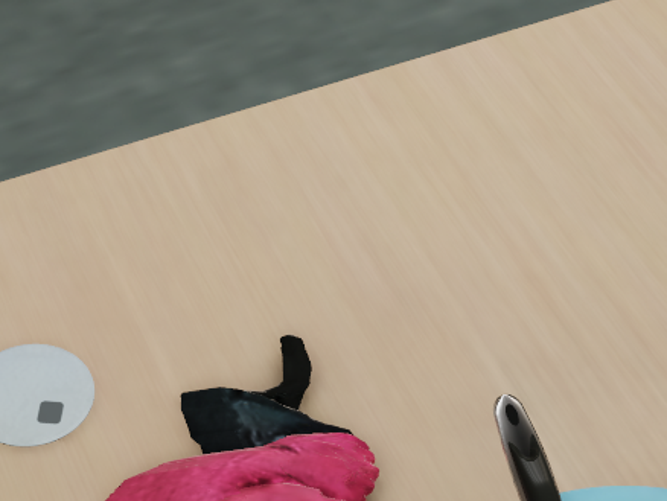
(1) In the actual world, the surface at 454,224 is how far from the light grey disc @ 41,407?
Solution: Approximately 30.0 centimeters.
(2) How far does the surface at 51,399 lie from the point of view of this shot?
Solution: Approximately 103.4 centimeters.
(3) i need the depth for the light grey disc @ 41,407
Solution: Approximately 103.0 centimeters.
